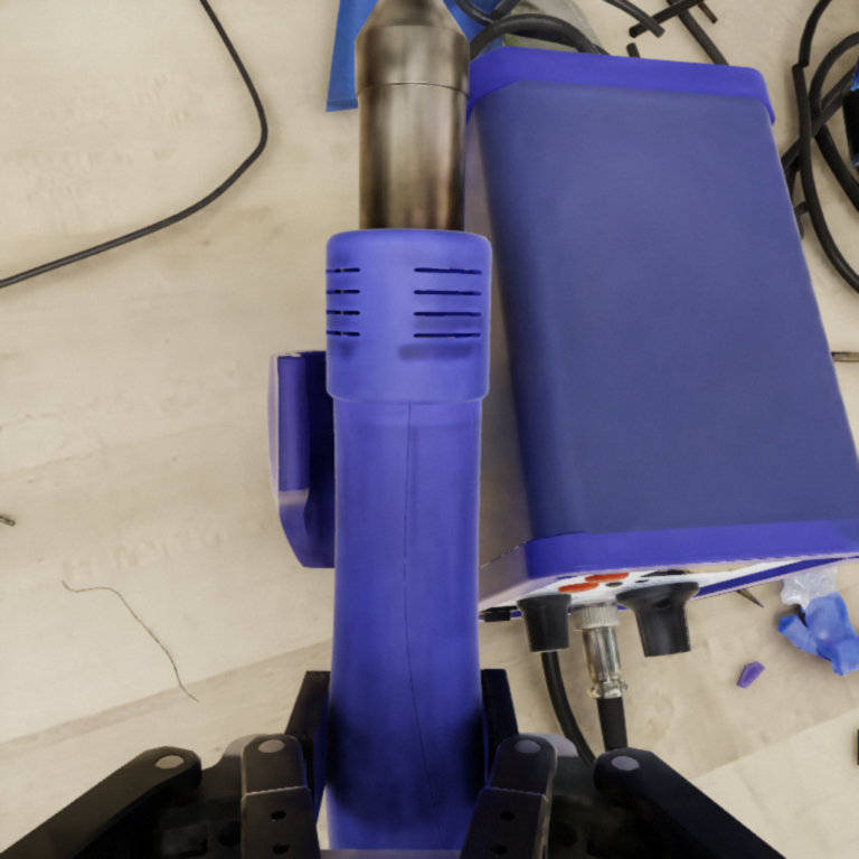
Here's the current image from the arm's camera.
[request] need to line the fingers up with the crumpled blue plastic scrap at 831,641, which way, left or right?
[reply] To line up with the crumpled blue plastic scrap at 831,641, the gripper must shift right.
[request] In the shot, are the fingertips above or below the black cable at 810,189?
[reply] In the shot, the fingertips are below the black cable at 810,189.
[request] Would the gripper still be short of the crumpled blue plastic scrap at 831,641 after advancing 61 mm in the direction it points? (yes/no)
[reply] yes
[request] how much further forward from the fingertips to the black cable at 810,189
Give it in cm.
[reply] The gripper's remaining advance to be level with the black cable at 810,189 is 22.2 cm.
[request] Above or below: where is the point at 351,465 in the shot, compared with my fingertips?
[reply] The point at 351,465 appears above the fingertips in the shot.
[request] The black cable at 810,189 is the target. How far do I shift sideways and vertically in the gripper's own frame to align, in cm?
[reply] The sideways and vertical offset from the gripper's axis to the black cable at 810,189 is 19.8 cm right and 16.6 cm up.
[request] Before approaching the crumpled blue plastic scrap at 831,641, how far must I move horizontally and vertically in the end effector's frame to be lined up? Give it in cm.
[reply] To center the crumpled blue plastic scrap at 831,641 on the tool axis, the gripper moves 17.3 cm right and 3.2 cm down.
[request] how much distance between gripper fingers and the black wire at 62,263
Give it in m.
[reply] The black wire at 62,263 lies roughly 0.219 m from the fingertips.
